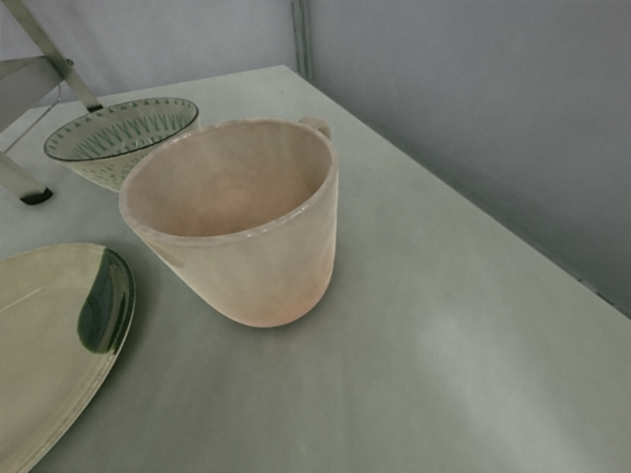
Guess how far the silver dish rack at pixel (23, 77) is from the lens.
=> Approximately 27.7 cm.
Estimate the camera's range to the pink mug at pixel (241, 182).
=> Approximately 14.5 cm.
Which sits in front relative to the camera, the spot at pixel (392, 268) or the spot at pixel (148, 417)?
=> The spot at pixel (148, 417).
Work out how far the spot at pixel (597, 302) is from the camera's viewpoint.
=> Approximately 13.5 cm.
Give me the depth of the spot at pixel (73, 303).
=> Approximately 14.8 cm.
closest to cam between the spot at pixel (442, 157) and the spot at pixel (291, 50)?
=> The spot at pixel (442, 157).
